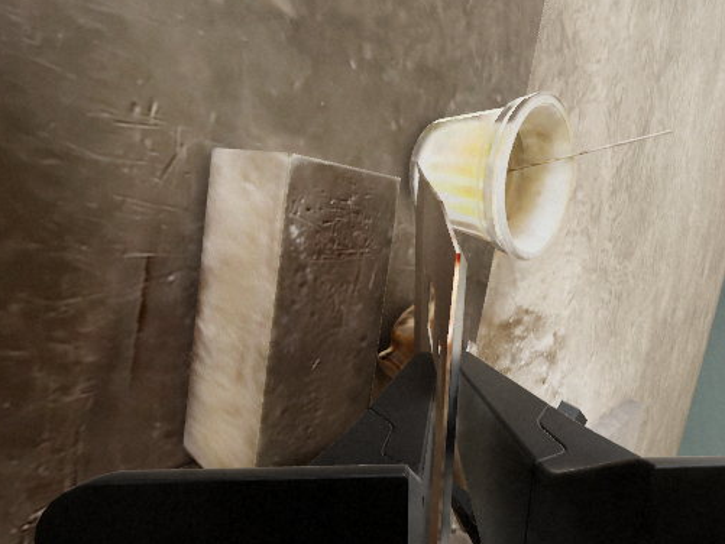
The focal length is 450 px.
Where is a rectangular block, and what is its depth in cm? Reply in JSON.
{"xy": [281, 407], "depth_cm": 20.0}
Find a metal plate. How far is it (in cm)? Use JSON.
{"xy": [446, 258], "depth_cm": 11.2}
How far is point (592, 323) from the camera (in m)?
0.889
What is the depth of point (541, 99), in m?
0.285
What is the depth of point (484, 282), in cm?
44.8
